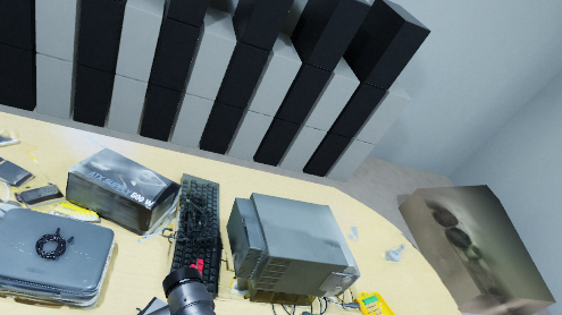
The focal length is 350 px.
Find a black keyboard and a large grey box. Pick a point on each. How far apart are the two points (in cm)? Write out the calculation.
Black keyboard: pixel (210, 248), depth: about 102.9 cm
Large grey box: pixel (303, 266), depth: about 88.1 cm
Difference across the image: about 24.1 cm
Depth difference = 102.9 - 88.1 = 14.8 cm
Distance = sqrt(difference across the image^2 + depth difference^2) = sqrt(24.1^2 + 14.8^2) = 28.3 cm
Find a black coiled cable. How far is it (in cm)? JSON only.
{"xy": [49, 238], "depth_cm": 83.1}
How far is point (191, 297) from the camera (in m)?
0.412
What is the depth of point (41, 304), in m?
0.795
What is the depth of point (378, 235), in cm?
140.8
